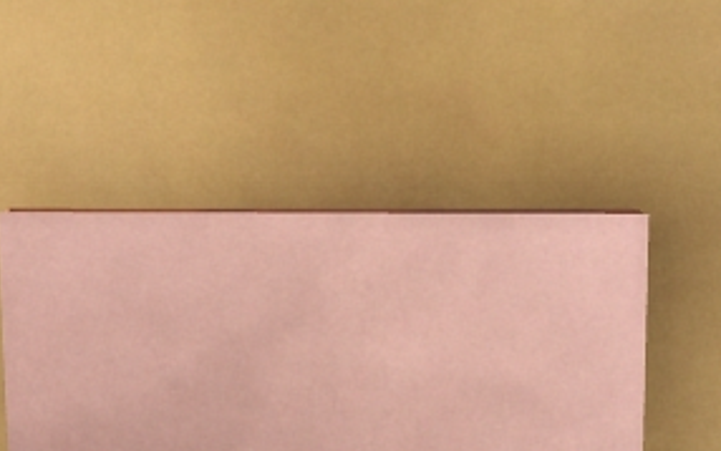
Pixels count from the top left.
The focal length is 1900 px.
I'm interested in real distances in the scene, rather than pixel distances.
The estimated distance from the point at (x=61, y=54) to the point at (x=518, y=157) is 36 mm.
The point at (x=588, y=275) is at a depth of 111 mm.
Relative to the camera, the point at (x=61, y=54) sits at a depth of 147 mm.
The real-world distance between the point at (x=455, y=359) and the point at (x=588, y=275) is approximately 9 mm.
Seen from the camera, the point at (x=122, y=374) lies at a depth of 113 mm.
